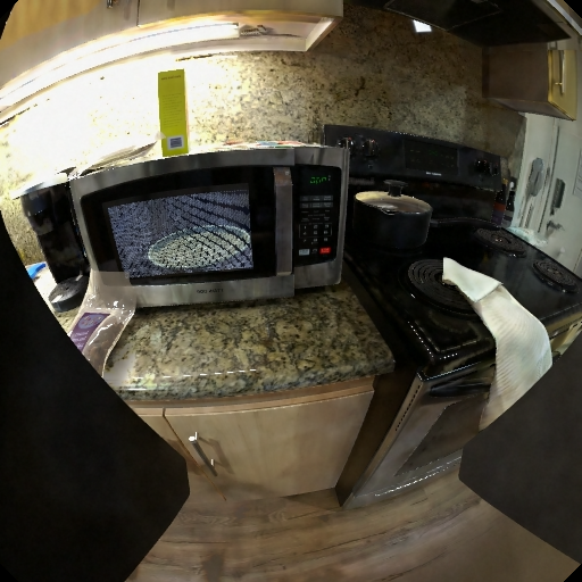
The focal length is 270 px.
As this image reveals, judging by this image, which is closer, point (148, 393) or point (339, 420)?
point (148, 393)

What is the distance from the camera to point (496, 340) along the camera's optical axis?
33.5 cm

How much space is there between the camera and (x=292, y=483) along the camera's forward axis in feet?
2.40

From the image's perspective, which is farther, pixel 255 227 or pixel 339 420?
pixel 339 420

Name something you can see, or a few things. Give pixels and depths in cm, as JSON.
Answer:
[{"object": "cabinet door", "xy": [232, 443], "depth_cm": 51.7}]

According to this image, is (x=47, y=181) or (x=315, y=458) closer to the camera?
(x=47, y=181)

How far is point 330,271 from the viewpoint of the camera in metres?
0.53

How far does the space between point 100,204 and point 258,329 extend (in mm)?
349

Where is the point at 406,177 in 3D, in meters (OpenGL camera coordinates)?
(0.353, 0.346, -0.742)

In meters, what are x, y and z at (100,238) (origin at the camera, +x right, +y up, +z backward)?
(-0.329, 0.091, -0.390)

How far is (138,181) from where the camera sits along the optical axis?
0.36m

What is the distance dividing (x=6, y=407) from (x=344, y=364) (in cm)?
41.7

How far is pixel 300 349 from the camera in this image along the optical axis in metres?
0.43

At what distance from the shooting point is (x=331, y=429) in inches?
21.43

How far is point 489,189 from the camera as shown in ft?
2.63

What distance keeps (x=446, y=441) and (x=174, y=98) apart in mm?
937

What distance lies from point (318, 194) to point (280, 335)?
247 mm

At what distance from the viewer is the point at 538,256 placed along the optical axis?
645 millimetres
